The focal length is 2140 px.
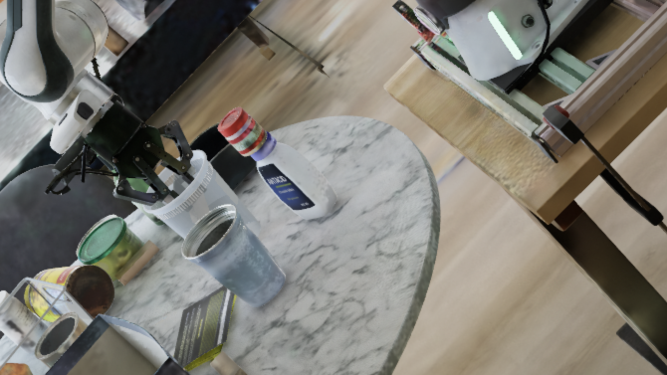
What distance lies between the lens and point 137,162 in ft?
9.645

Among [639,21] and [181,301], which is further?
[181,301]

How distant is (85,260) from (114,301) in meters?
0.076

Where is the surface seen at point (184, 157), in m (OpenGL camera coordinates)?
(-0.206, 0.041, -2.961)

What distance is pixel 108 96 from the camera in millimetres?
2927

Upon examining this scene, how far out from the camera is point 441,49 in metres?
3.027

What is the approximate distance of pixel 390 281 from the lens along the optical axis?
8.704ft

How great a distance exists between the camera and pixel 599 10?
2.770 meters

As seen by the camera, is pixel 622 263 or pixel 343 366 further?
pixel 622 263

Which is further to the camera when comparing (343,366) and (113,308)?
(113,308)

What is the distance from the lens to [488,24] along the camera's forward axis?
2.758 metres

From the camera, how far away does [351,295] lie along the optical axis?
269.4 cm

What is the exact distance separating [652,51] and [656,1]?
3.41 inches

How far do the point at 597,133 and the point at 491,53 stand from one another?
23.3 cm

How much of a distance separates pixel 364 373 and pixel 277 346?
0.224 m

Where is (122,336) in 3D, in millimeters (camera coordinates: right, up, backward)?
(-284, -202, -2890)

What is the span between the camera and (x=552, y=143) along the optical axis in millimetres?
2625

